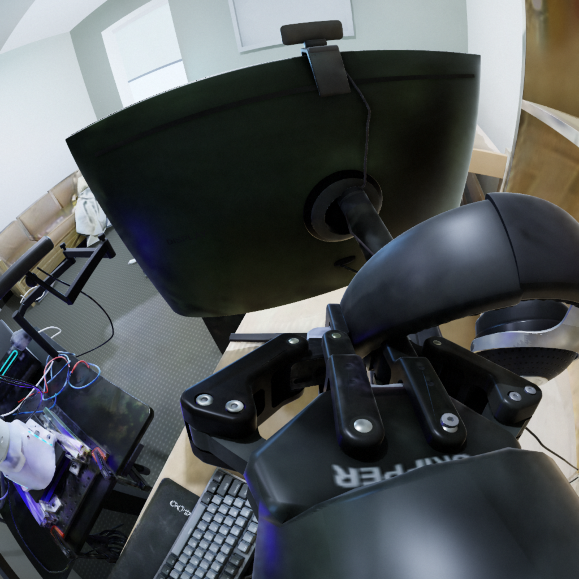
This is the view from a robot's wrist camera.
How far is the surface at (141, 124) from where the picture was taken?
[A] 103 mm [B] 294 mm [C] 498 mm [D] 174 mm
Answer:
B
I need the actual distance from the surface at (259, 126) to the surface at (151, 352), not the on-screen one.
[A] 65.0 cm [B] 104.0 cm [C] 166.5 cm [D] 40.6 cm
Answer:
C
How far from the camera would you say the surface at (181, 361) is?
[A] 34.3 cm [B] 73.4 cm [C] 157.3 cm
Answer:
C
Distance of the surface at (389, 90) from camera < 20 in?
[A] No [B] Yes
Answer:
B
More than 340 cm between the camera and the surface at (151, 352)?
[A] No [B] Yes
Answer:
A
